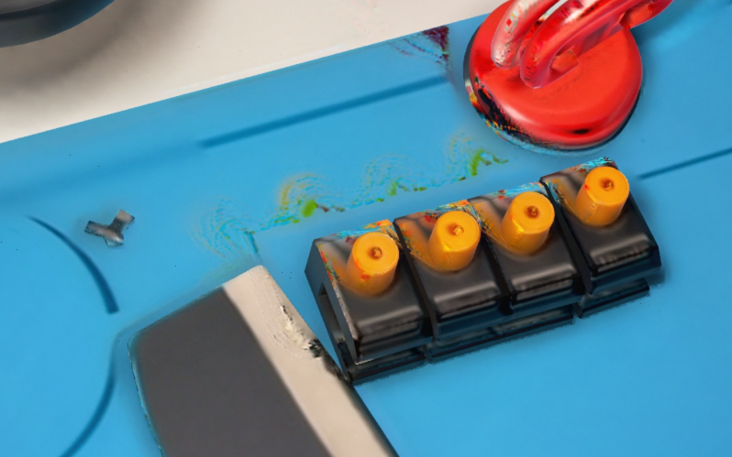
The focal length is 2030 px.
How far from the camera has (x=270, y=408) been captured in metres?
0.56

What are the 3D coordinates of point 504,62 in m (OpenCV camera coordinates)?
(0.040, -0.048, 0.584)

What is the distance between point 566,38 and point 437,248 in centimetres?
6.9

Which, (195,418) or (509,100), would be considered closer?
(195,418)

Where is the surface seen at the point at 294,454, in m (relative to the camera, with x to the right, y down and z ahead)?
(-0.019, 0.062, 0.556)

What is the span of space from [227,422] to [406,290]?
61 mm

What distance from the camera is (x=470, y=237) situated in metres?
0.56

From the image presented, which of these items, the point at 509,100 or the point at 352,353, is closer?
the point at 352,353

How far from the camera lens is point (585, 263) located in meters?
0.57

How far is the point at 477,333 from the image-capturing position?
578 mm

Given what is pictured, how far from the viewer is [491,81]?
61.1cm

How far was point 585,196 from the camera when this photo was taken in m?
0.57

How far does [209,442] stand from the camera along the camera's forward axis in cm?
55.4

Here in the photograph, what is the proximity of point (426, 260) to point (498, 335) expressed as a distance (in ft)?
0.11

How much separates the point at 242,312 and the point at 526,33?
0.11 metres

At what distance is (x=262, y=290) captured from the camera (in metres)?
0.57
